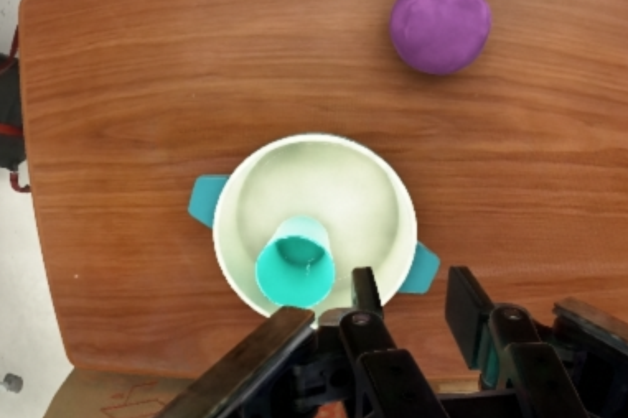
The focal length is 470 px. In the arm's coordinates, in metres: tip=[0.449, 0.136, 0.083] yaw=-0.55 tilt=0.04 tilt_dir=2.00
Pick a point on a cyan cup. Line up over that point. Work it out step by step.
Cyan cup: pixel (305, 246)
Going straight down, the gripper lands at: (374, 194)
Offset right in the picture ≈ -0.049 m
Offset up in the picture ≈ -0.038 m
Picture right, in the arm's axes = (cos(yaw), sin(yaw)) = (cos(-0.55), sin(-0.55)) = (0.853, -0.523)
Picture up, in the arm's axes = (-sin(yaw), cos(yaw)) = (0.523, 0.853)
Move = offset right × picture right + offset up × picture up = -0.049 × (0.853, -0.523) + (-0.038) × (0.523, 0.853) = (-0.062, -0.007) m
Goal = tip + move = (0.449, 0.136) + (-0.062, -0.007) = (0.387, 0.129) m
Length of the move = √((-0.062)² + (-0.007)²) = 0.062 m
Lined up before moving (within 0.02 m)? 0.062 ≥ 0.02, so no
